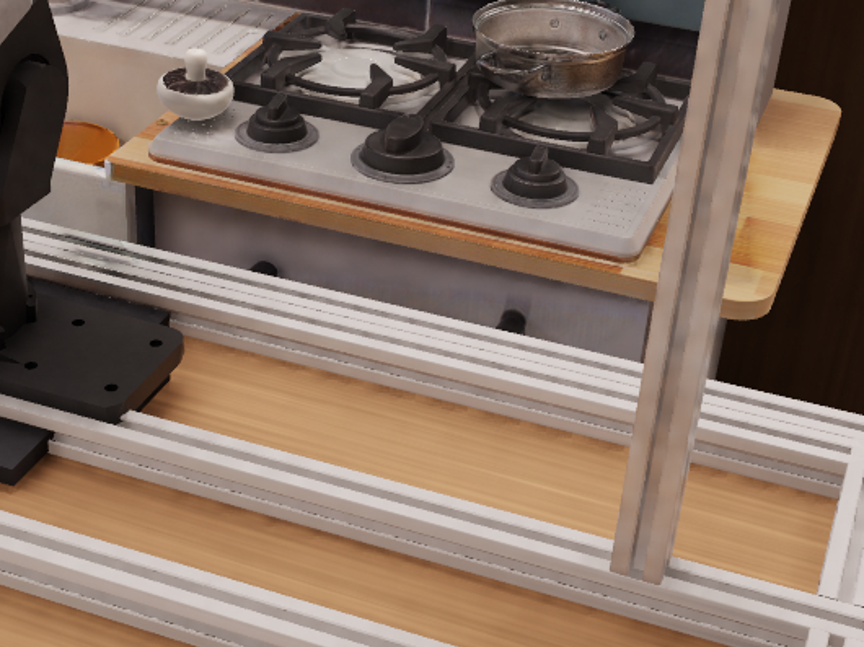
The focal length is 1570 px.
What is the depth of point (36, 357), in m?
0.691
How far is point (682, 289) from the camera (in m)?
0.529
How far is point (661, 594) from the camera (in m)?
0.591
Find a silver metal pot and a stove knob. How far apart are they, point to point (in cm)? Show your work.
Silver metal pot: pixel (568, 52), depth ≈ 99.9 cm
Stove knob: pixel (551, 181), depth ≈ 86.3 cm
Offset across the image ≈ 10.4 cm
Depth offset = 99.9 - 86.3 = 13.6 cm
Total distance = √(offset across the image² + depth offset²) = √(10.4² + 13.6²) = 17.1 cm
